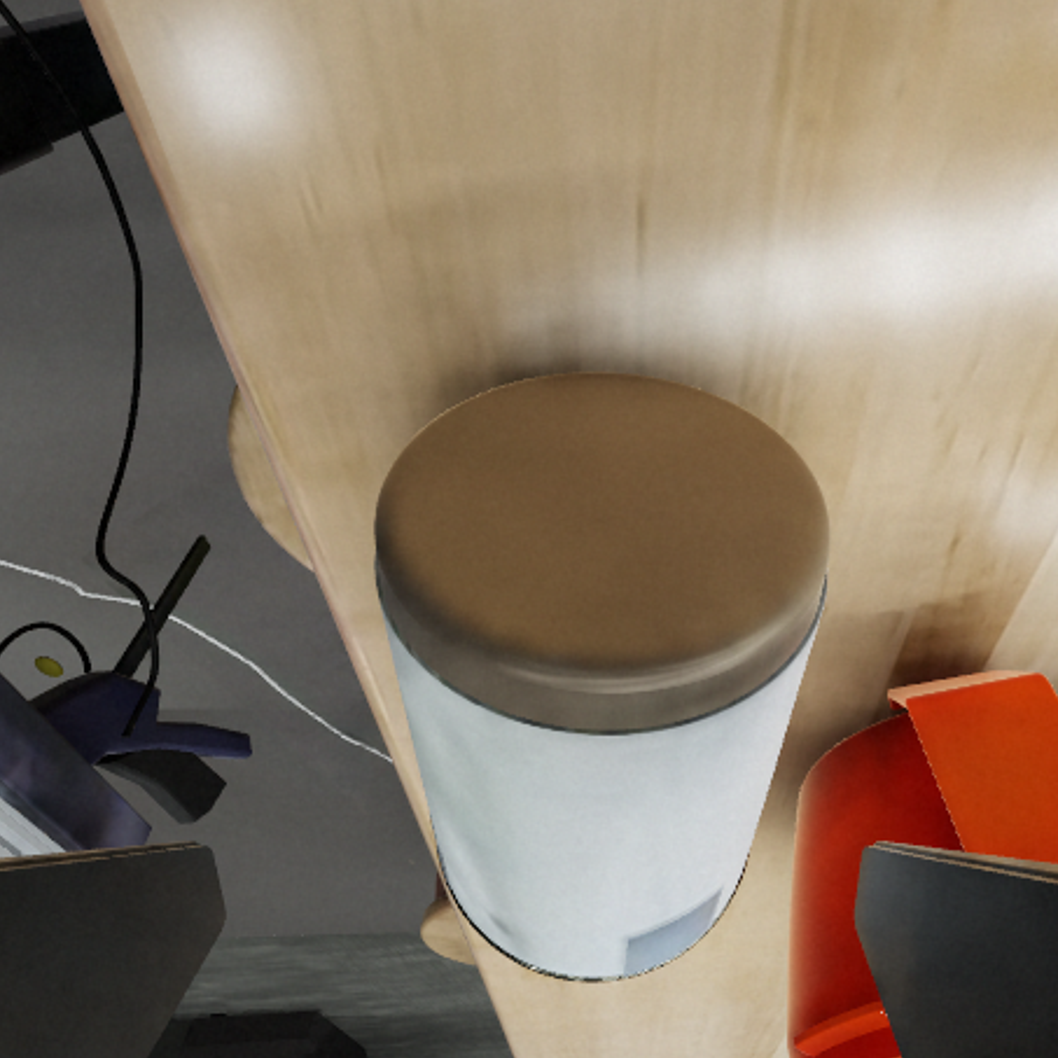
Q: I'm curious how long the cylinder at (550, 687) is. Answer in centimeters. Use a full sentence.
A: The length of the cylinder at (550, 687) is about 11.2 cm.
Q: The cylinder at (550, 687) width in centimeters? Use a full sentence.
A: The true width of the cylinder at (550, 687) is 6.0 cm.
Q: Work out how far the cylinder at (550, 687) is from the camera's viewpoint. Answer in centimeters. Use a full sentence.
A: The camera sees the cylinder at (550, 687) at a depth of 8.0 cm.
